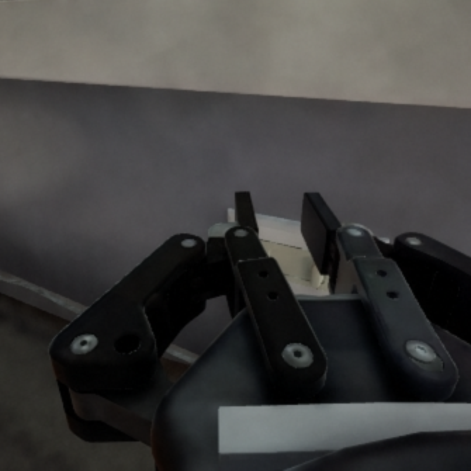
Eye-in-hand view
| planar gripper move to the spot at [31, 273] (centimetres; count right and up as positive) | [-27.1, -20.6] |
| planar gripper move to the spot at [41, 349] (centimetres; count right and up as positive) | [-25.7, -29.4] |
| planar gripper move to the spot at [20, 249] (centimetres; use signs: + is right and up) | [-27.8, -17.0] |
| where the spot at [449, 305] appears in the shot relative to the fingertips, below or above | below |
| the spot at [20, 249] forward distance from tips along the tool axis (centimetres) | 24.5 |
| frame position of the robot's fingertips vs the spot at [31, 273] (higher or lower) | higher |
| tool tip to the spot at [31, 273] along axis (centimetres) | 24.3 |
